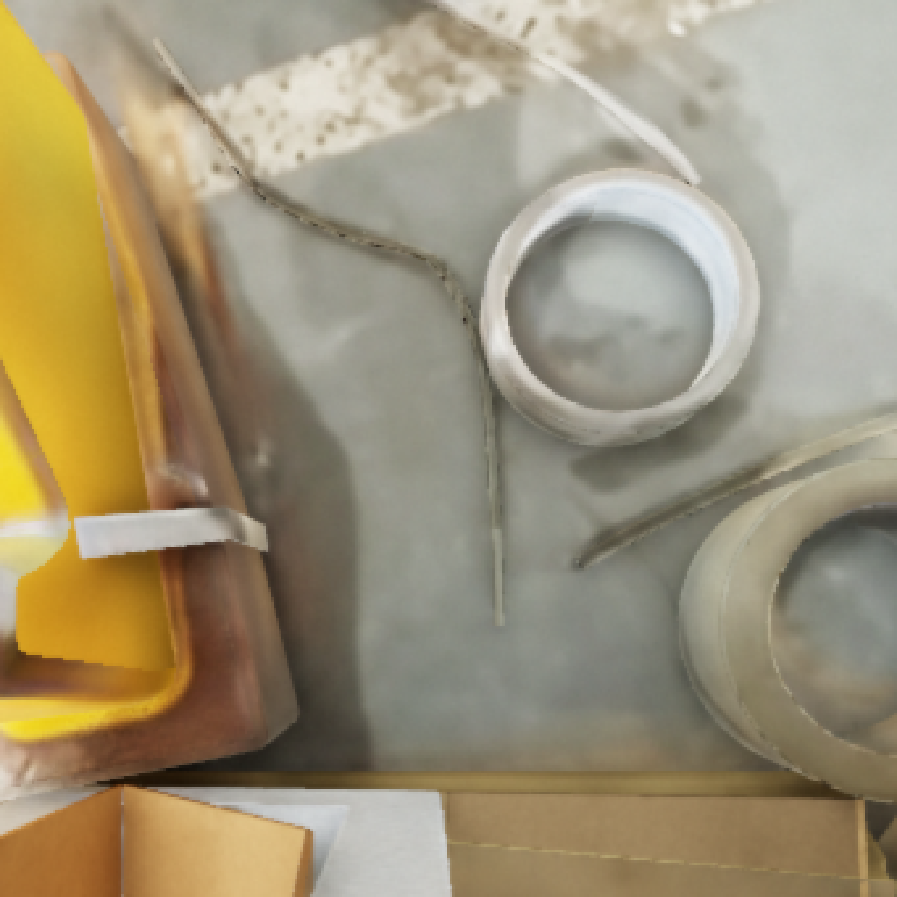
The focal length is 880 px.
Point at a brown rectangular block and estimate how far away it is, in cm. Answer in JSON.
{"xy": [224, 677], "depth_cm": 26.3}
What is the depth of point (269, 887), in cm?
20.1
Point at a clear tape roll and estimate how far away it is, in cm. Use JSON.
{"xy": [661, 198], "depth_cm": 29.9}
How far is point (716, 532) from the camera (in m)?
0.304
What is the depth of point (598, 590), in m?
0.316
